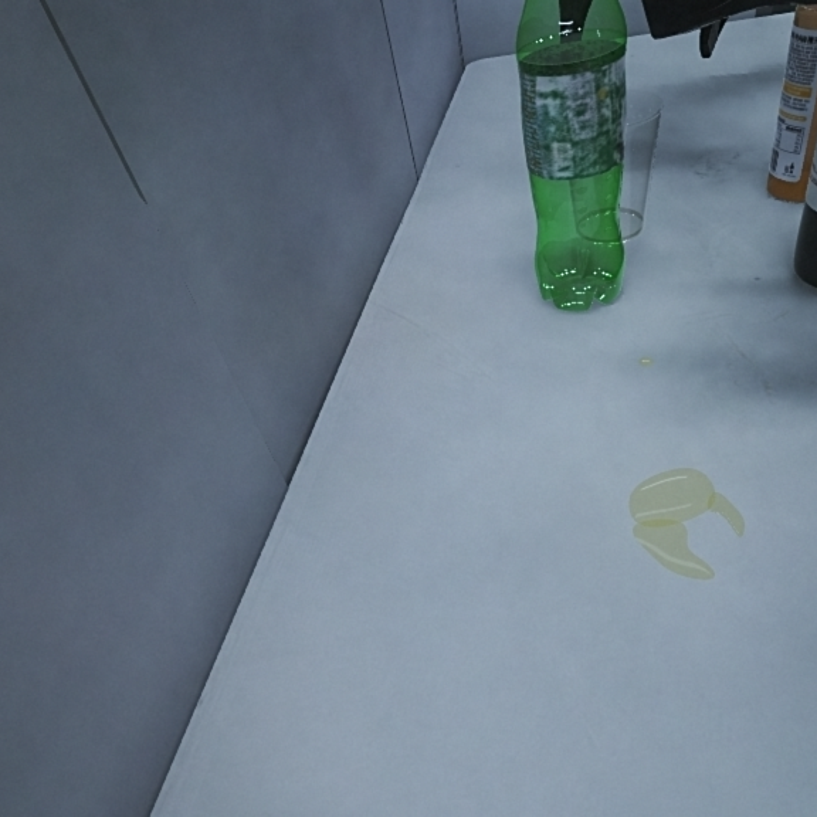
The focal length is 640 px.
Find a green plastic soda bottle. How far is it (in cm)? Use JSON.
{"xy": [582, 139], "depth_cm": 36.7}
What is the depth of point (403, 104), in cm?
61.4
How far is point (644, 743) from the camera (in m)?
0.245
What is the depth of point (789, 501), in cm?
31.0
